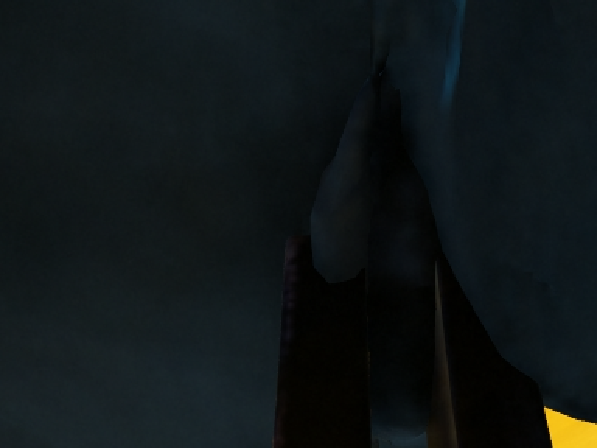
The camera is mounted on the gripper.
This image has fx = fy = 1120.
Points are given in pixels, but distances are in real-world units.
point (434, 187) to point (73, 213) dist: 0.044 meters.
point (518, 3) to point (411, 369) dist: 0.042 meters.
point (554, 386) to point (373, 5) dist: 0.035 meters.
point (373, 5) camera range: 0.094 meters.
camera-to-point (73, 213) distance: 0.122 meters.
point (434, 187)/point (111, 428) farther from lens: Point (111, 428).
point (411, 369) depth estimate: 0.100 meters.
